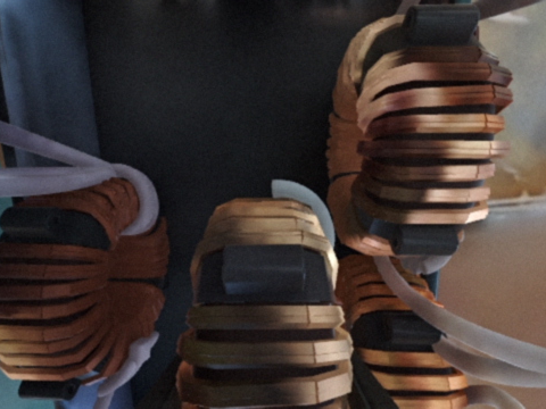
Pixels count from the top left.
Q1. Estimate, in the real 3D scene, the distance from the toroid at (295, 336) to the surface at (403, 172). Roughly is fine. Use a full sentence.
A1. The estimated distance from the surface at (403, 172) to the toroid at (295, 336) is 6 centimetres.

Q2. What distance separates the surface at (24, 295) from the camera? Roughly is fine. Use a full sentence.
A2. From where the picture was taken, the surface at (24, 295) is about 11 centimetres away.

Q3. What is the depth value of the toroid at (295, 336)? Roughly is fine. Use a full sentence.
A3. The camera's distance to the toroid at (295, 336) comes out to 7 centimetres.

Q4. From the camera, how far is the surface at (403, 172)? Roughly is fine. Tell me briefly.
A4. The depth at the surface at (403, 172) is 10 centimetres.

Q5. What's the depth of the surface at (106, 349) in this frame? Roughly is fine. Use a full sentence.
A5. The estimated depth of the surface at (106, 349) from the camera is 13 centimetres.

